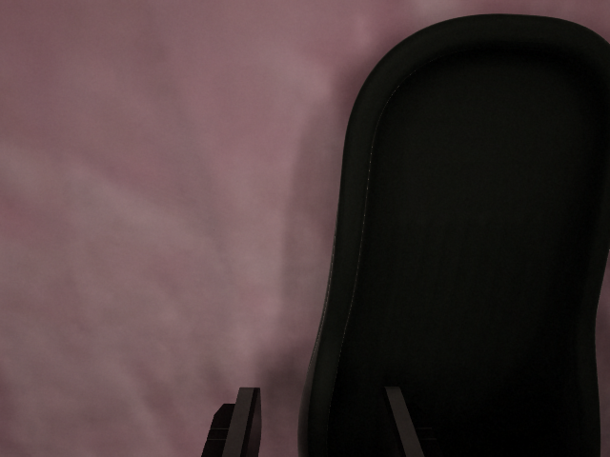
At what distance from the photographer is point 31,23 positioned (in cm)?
12.0

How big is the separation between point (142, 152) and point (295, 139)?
5.4 cm

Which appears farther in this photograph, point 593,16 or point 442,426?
point 442,426

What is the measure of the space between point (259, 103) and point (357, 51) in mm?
35

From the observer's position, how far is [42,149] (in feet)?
0.443

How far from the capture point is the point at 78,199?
0.142 meters

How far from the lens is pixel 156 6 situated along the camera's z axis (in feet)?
0.387

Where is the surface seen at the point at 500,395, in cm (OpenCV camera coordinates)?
(7.9, 6.8, 15.8)

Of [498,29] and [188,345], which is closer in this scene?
[498,29]

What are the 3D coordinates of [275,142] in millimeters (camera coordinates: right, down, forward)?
(-10, -30, 134)

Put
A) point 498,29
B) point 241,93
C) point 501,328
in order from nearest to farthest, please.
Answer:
point 498,29 → point 241,93 → point 501,328

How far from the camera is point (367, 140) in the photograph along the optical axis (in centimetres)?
11.1

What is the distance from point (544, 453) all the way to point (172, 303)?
0.535ft

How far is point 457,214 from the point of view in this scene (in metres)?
0.130

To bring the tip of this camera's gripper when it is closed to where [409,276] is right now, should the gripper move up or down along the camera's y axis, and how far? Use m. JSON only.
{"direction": "up", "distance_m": 0.049}

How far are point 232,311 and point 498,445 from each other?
129mm

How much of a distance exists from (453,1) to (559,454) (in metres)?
0.162

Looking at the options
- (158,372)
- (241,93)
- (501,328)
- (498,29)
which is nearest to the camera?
(498,29)

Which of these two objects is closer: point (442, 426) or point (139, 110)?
point (139, 110)

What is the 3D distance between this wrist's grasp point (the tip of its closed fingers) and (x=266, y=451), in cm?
7.7

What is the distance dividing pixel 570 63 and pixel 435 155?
0.145ft

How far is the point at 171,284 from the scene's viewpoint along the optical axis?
0.156 meters

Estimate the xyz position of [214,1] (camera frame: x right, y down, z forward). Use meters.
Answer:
(-0.027, -0.068, 0.117)

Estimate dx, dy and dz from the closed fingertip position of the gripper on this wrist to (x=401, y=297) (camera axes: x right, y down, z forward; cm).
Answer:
(3.0, -4.0, 0.7)

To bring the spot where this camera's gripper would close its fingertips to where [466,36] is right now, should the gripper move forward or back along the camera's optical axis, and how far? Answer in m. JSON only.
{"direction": "back", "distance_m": 0.032}

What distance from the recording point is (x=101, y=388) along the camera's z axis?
17.7 cm

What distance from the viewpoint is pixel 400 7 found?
117 mm
